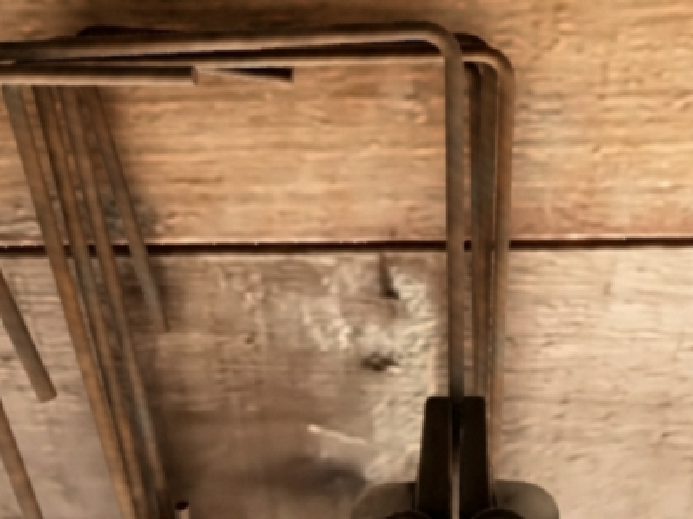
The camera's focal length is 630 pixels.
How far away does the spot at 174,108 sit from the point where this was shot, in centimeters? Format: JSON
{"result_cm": 16.3}
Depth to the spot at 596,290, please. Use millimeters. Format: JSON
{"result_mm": 165}
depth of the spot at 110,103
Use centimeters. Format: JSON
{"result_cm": 16.5}
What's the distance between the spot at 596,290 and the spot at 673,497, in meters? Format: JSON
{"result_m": 0.079}
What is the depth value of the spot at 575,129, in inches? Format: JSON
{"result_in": 5.8}
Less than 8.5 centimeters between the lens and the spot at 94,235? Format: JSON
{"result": false}
